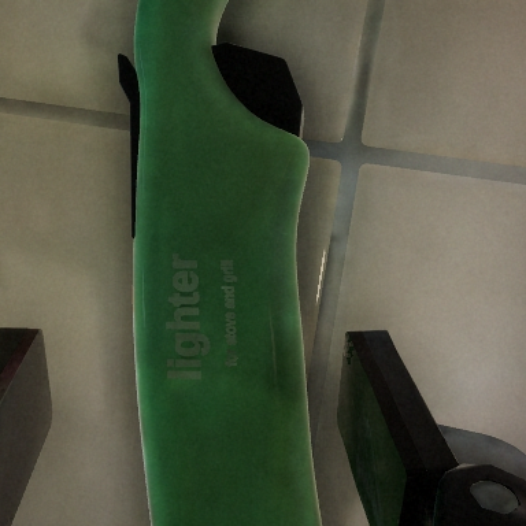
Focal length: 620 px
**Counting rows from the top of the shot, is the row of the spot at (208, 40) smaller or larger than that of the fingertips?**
smaller

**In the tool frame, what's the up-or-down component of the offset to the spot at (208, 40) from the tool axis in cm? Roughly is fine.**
6 up

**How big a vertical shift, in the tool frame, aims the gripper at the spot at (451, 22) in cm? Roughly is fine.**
6 up

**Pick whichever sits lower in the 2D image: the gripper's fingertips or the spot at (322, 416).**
the spot at (322, 416)

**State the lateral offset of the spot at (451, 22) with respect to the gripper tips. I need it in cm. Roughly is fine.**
6 right

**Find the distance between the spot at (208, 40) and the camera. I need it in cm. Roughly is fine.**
13

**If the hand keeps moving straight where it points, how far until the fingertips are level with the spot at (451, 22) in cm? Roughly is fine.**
5

